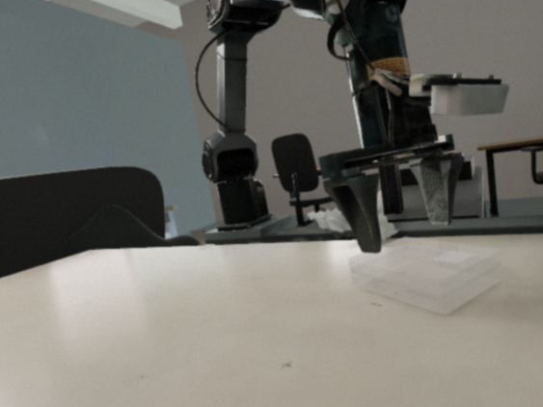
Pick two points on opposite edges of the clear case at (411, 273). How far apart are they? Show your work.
True span ≈ 12.9 cm
Endpoints: (349, 265), (493, 284)
Span in pixels = √((493 − 349)² + (284 − 265)²) = 145 px
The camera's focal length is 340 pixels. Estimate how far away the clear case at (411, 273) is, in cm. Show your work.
Distance = focal length × true span ÷ span in pixels = 340 × 12.9 ÷ 145 = 30.2 cm
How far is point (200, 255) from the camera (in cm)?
59.9
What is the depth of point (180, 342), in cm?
29.4
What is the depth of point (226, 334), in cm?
29.6
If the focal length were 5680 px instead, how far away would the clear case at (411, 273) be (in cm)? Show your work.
Distance = focal length × true span ÷ span in pixels = 5680 × 12.9 ÷ 145 = 505.3 cm
